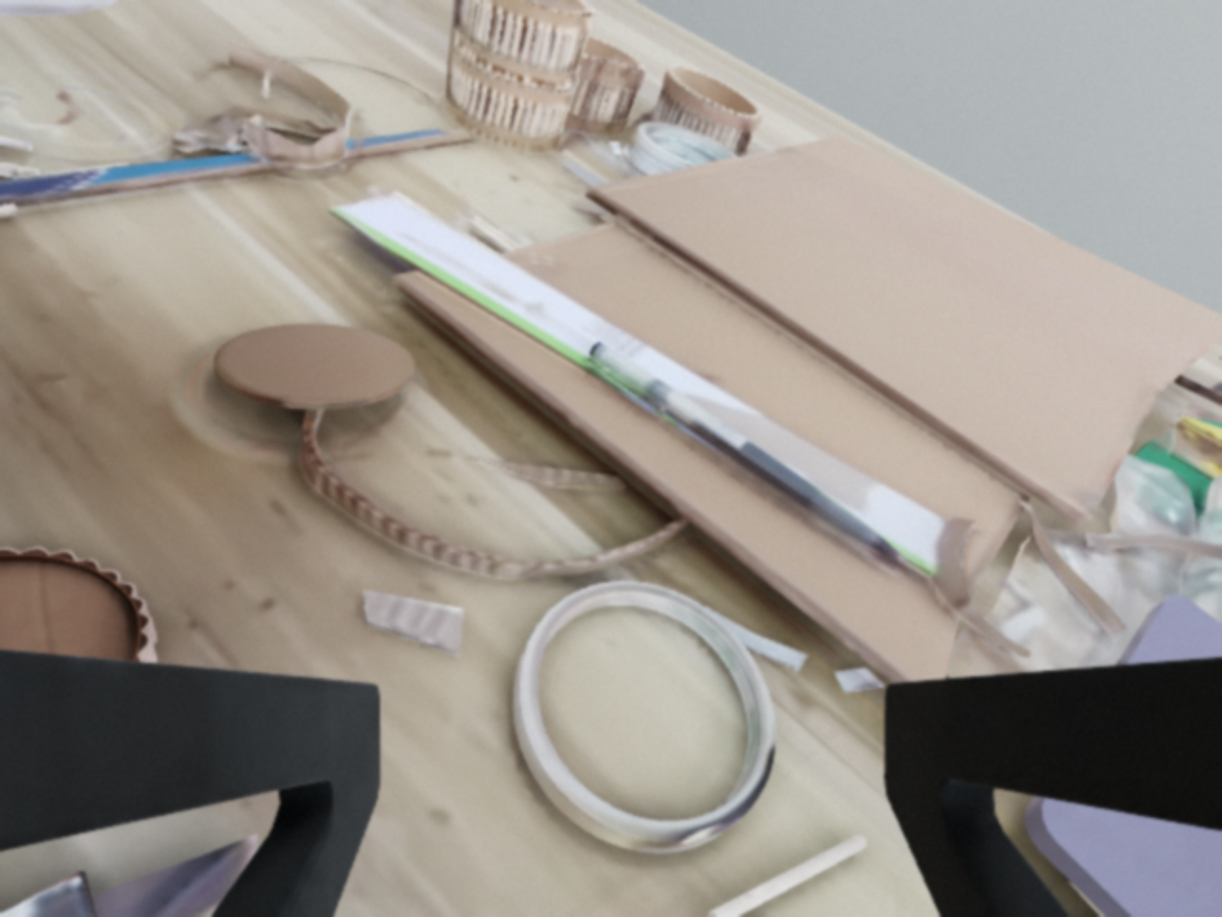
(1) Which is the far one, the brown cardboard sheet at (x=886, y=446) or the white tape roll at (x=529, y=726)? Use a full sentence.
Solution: Of the brown cardboard sheet at (x=886, y=446) and the white tape roll at (x=529, y=726), the one with the larger depth is the brown cardboard sheet.
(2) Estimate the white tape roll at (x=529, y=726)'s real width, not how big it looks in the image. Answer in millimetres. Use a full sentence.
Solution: In reality, the white tape roll at (x=529, y=726) is 87 millimeters wide.
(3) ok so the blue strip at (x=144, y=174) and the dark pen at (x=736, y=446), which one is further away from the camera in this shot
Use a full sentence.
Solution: Comparing how far the blue strip at (x=144, y=174) and the dark pen at (x=736, y=446) are from the camera, the farther is the blue strip.
